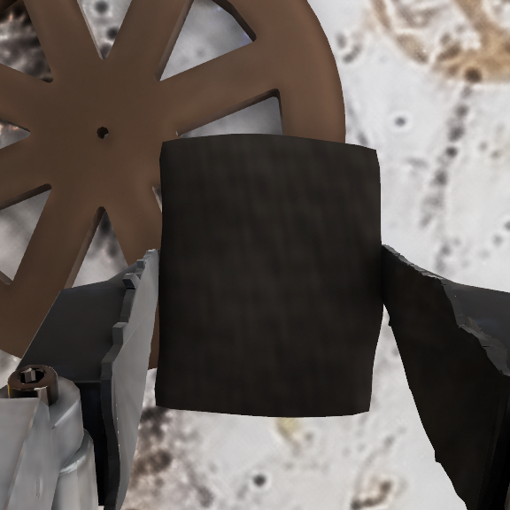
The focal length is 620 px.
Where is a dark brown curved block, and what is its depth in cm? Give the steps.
Position in the image: (263, 288)
Edge pixels: (267, 416), (273, 134)
Apparent size = √((273 - 267)² + (416 - 134)²) = 282 px
Real size ≈ 5.7 cm
Distance = focal length · real size / apparent size = 620 · 5.7 / 282 = 12.5 cm
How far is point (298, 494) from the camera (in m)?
0.169
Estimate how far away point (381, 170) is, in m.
0.172
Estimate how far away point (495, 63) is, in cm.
17.1
